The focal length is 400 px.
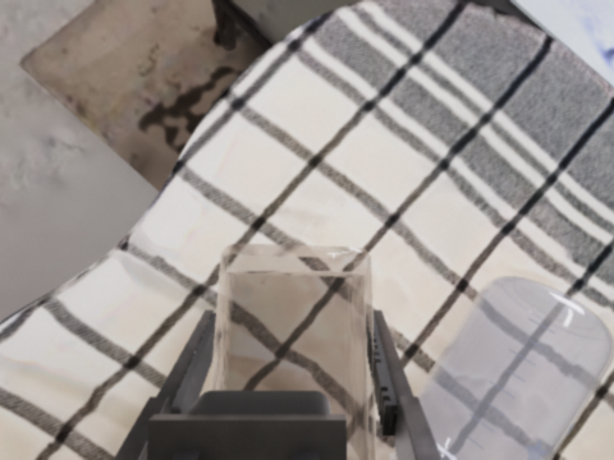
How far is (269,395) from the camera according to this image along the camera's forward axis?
0.228ft

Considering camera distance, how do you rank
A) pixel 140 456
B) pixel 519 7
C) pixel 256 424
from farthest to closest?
pixel 519 7 → pixel 140 456 → pixel 256 424

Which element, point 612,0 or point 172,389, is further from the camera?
point 612,0

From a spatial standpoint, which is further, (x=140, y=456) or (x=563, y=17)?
(x=563, y=17)

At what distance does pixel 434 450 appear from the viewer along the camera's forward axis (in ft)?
0.335

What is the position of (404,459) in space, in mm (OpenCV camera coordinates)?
(27, 64, 112)

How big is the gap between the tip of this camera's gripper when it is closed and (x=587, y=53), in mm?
405

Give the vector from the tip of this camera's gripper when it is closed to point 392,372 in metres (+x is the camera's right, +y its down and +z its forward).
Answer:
(0.035, 0.007, -0.039)

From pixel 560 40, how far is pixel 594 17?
47 millimetres

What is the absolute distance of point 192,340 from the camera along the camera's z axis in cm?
15.4

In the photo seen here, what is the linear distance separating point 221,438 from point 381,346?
10.3 centimetres

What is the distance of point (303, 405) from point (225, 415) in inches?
0.53

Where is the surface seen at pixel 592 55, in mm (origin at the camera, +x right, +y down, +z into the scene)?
(275, -167, 384)

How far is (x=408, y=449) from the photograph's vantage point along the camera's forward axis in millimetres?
107

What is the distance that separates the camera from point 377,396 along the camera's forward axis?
0.135 metres

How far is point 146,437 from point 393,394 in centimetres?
7.2

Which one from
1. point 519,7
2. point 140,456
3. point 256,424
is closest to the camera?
point 256,424

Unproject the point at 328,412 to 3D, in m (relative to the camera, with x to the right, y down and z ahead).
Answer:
(0.003, 0.029, 0.065)

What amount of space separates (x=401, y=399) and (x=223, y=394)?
0.223 feet

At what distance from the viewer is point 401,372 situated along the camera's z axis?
136 millimetres

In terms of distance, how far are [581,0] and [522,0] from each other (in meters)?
0.063

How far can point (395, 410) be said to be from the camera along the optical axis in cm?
12.2

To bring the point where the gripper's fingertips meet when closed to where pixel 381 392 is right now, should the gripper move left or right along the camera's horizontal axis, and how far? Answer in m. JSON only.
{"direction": "right", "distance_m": 0.030}

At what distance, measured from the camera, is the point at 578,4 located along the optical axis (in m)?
0.388

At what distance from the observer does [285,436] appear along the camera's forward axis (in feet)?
0.180

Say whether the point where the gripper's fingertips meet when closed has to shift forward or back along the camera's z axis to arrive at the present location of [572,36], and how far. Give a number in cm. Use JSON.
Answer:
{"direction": "forward", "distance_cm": 20.9}

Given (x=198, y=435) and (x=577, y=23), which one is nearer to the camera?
(x=198, y=435)
